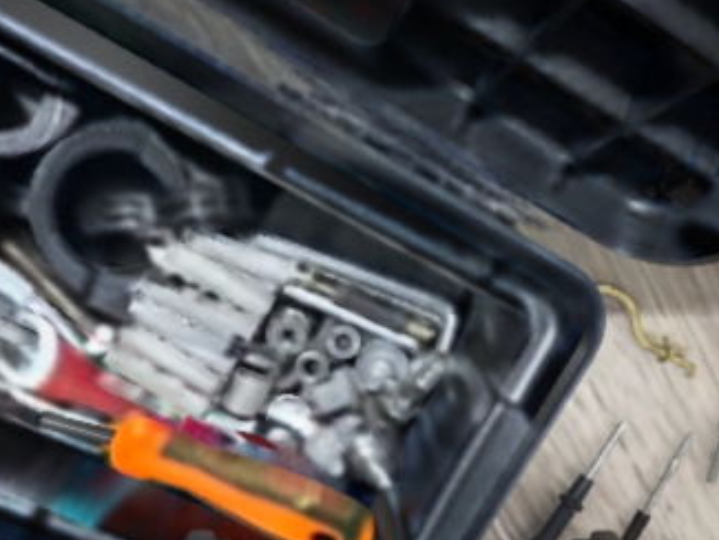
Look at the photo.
How long would a straight line from the dark ring at (49, 284) to the surface at (408, 69) be, in centimetres? Roughly is fine. Digits only. 11
How long would a straight line from the surface at (425, 273) to the surface at (275, 116) be, in centimetres? Roughly is fine. Digits only. 7
How long would a straight line from the surface at (248, 120) to the surface at (622, 47) be, in centimetres? Roughly is fine. Digits only. 7
How long would a straight line from the surface at (432, 120) to the surface at (624, 96) be, in centimetres? Roughly is fine. Digits only. 4
From where this photo was taken, how far away is the dark ring at (49, 284), in centimetres? Roughly is fine. Digits only. 17
Between the surface at (624, 96) and the surface at (425, 273), which is further from where the shot was taken? surface at (425, 273)
